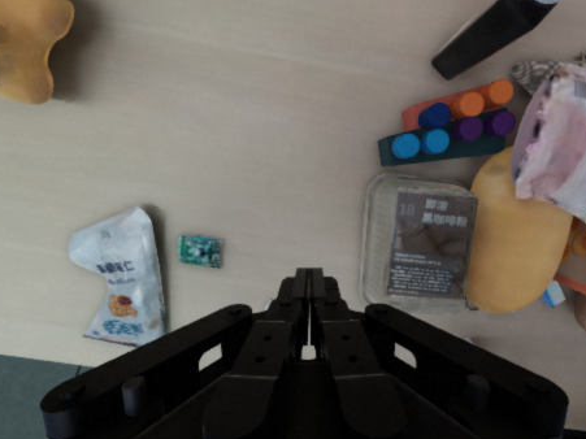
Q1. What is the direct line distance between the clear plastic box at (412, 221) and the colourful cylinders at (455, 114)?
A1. 0.121 m

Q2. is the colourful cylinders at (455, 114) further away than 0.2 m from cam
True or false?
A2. True

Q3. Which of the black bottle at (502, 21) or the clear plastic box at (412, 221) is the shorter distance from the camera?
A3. The black bottle

